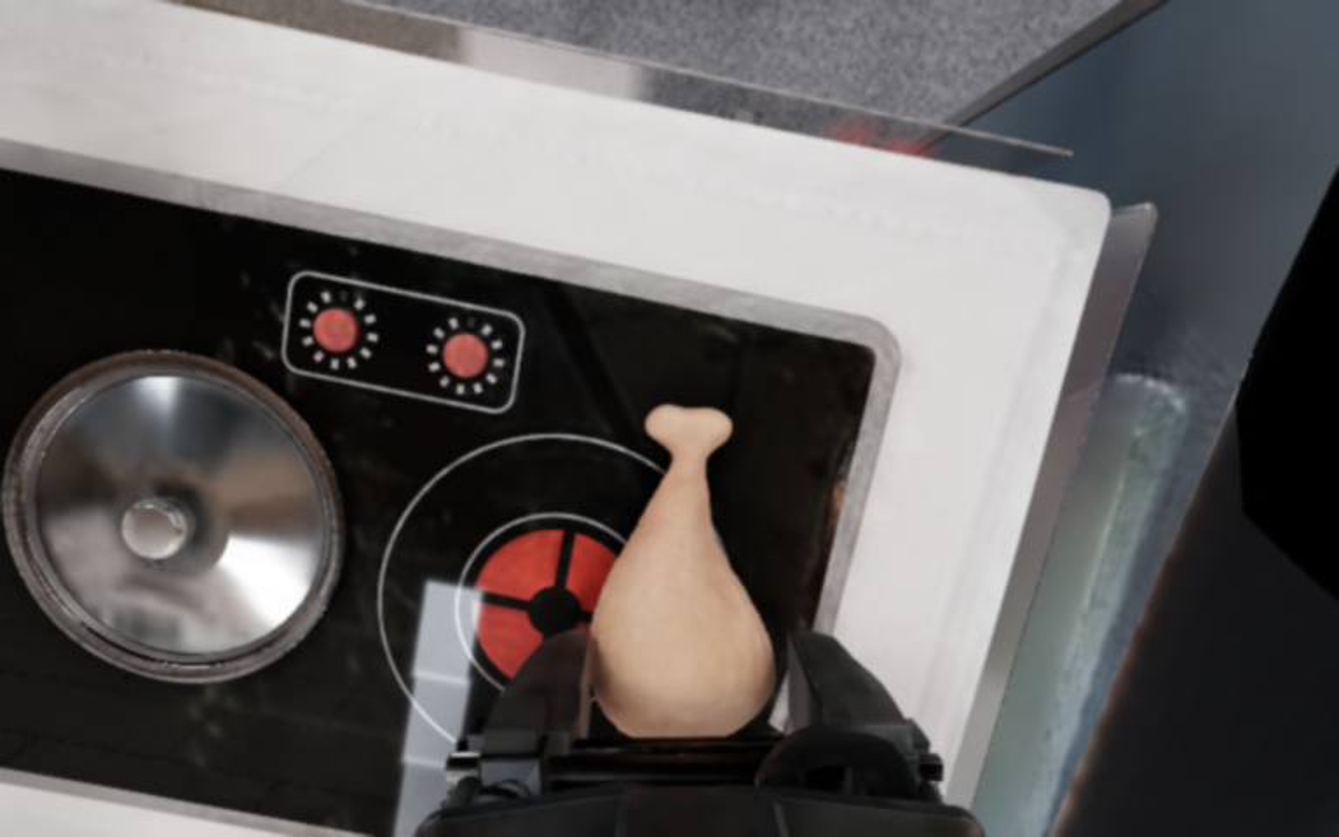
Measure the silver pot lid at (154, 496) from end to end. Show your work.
Physical size: about 10.0 cm
Edge pixels: (48, 390), (299, 641)
Apparent size = sqrt((299 - 48)^2 + (641 - 390)^2) = 355 px
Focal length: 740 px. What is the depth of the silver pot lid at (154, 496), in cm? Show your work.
Depth = focal length * physical size / apparent size = 740 * 10.0 / 355 = 20.8 cm
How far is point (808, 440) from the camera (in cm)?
21.3
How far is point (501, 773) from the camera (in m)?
0.142
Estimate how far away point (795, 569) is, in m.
0.219
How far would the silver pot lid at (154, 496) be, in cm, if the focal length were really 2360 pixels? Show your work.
Depth = focal length * physical size / apparent size = 2360 * 10.0 / 355 = 66.5 cm
